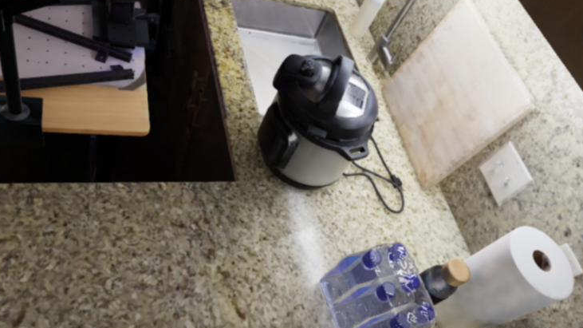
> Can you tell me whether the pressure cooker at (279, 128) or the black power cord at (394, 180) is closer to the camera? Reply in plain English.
The pressure cooker is in front.
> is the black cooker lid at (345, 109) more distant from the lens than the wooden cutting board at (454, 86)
Nope.
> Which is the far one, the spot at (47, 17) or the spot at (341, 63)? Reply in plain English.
The spot at (47, 17), it's more distant.
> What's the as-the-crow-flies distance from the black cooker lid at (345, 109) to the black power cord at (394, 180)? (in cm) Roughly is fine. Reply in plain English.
The distance is about 35 cm.
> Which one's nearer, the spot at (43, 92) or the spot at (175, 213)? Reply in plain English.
The spot at (175, 213) is in front.
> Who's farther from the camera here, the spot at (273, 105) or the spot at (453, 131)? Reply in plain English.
Looks like the spot at (453, 131).
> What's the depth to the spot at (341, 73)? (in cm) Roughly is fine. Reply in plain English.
93 cm.
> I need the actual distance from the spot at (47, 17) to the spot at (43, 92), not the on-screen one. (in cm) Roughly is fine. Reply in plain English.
Just about 25 cm.
